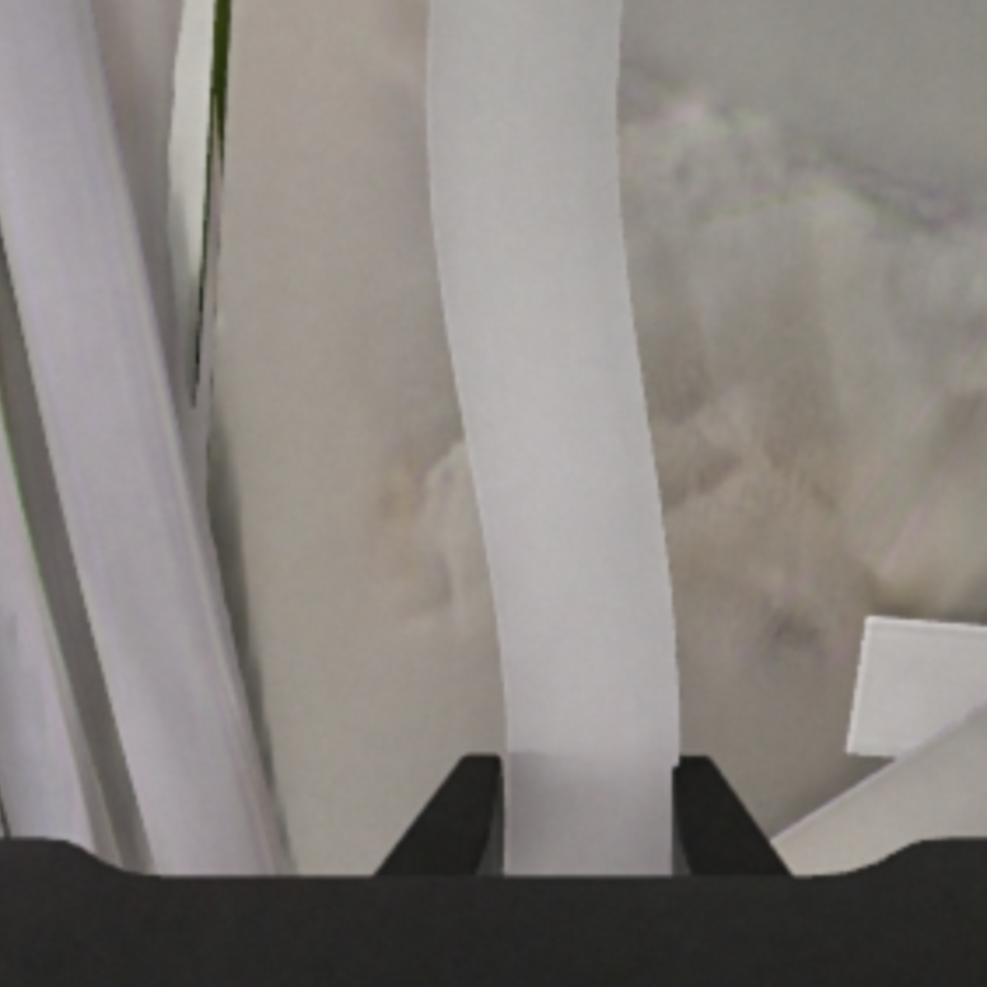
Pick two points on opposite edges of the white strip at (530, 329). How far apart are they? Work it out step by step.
Real span ≈ 1.8 cm
Opposite edges: (448, 333), (632, 326)
Apparent span = √((632 − 448)² + (333 − 326)²) = 184 px
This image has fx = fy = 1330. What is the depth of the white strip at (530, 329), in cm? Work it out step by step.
Depth = focal length × real span / apparent span = 1330 × 1.8 / 184 = 13.0 cm
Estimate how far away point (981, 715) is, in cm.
18.5
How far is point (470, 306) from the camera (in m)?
0.132
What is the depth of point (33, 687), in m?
0.193
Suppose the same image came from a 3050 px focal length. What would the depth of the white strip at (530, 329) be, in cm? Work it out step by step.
Depth = focal length × real span / apparent span = 3050 × 1.8 / 184 = 29.8 cm
